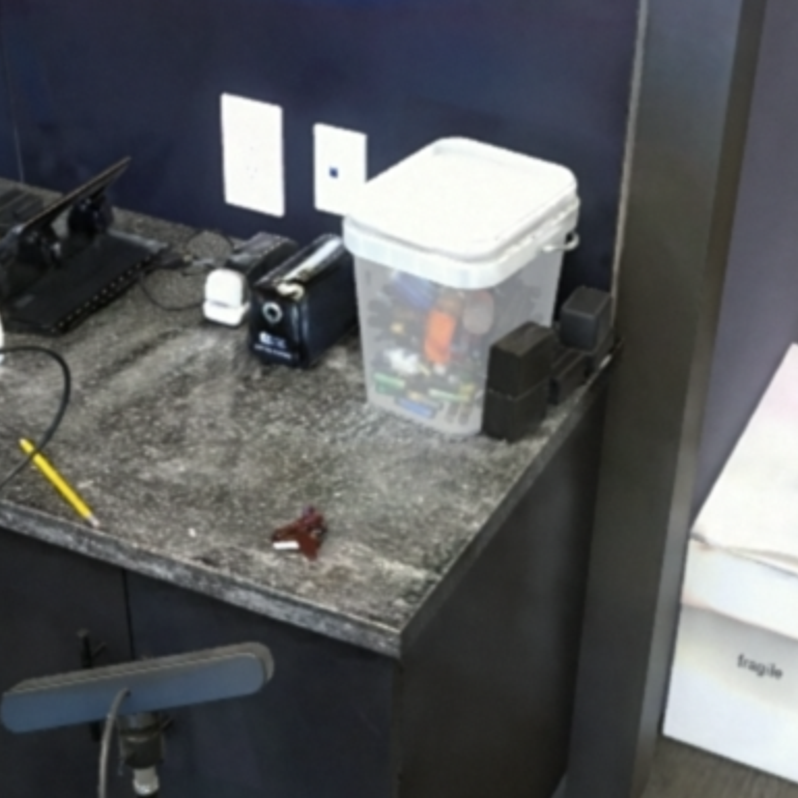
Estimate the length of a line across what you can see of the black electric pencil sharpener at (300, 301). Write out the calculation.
Real size ≈ 11.5 cm
Opposite edges: (277, 269), (333, 347)
Size in pixels = sqrt((333 - 277)^2 + (347 - 269)^2) = 96 px
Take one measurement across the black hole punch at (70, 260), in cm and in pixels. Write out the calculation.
Real size ≈ 14.3 cm
Opposite edges: (37, 213), (102, 306)
Size in pixels = sqrt((102 - 37)^2 + (306 - 213)^2) = 113 px
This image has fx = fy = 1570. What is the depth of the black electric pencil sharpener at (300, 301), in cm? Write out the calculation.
Depth = focal length * real size / size in pixels = 1570 * 11.5 / 96 = 188.1 cm
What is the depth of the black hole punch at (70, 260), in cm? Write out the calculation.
Depth = focal length * real size / size in pixels = 1570 * 14.3 / 113 = 198.7 cm
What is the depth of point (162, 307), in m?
1.96
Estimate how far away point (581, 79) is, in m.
1.80
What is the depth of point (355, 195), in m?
1.68
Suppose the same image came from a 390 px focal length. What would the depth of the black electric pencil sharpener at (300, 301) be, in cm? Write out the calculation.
Depth = focal length * real size / size in pixels = 390 * 11.5 / 96 = 46.7 cm
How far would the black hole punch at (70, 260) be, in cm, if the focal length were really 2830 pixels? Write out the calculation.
Depth = focal length * real size / size in pixels = 2830 * 14.3 / 113 = 358.1 cm
